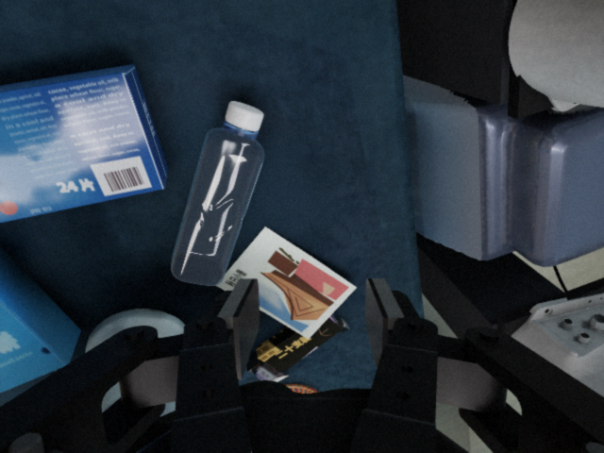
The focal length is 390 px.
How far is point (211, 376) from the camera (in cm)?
8.1
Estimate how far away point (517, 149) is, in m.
0.499
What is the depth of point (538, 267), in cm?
171.7
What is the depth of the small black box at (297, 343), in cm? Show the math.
Actual size ≈ 13.1 cm
Edges: (254, 374), (335, 318)
Size in the image = sqrt((335 - 254)^2 + (374 - 318)^2) = 98 px
Distance from the camera = focal length * actual size / size in the image = 390 * 13.1 / 98 = 52.1 cm
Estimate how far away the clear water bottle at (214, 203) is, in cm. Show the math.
Actual size ≈ 5.6 cm
Edges: (188, 195), (245, 214)
Size in the image = sqrt((245 - 188)^2 + (214 - 195)^2) = 60 px
Distance from the camera = focal length * actual size / size in the image = 390 * 5.6 / 60 = 36.4 cm
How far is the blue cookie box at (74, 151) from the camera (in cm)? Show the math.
Actual size ≈ 10.2 cm
Edges: (59, 76), (86, 204)
Size in the image = sqrt((86 - 59)^2 + (204 - 76)^2) = 131 px
Distance from the camera = focal length * actual size / size in the image = 390 * 10.2 / 131 = 30.4 cm
